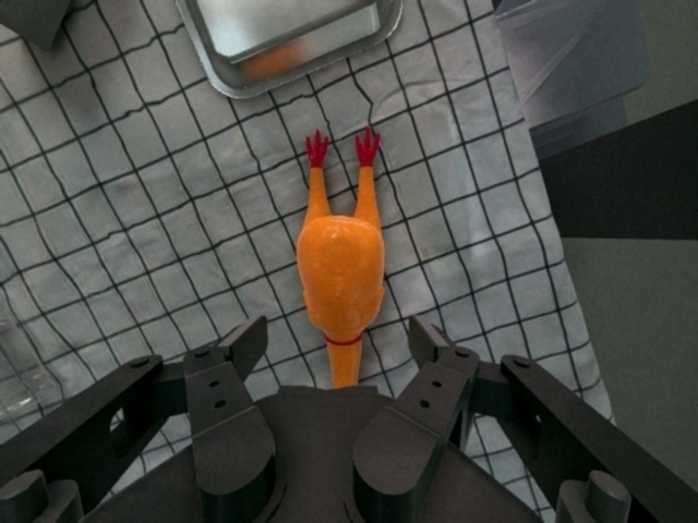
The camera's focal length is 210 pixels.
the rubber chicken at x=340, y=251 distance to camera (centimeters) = 14.5
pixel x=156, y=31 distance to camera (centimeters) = 19.3
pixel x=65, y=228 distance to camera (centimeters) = 21.6
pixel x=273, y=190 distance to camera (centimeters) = 20.9
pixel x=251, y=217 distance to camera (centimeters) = 21.4
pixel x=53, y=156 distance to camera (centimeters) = 20.8
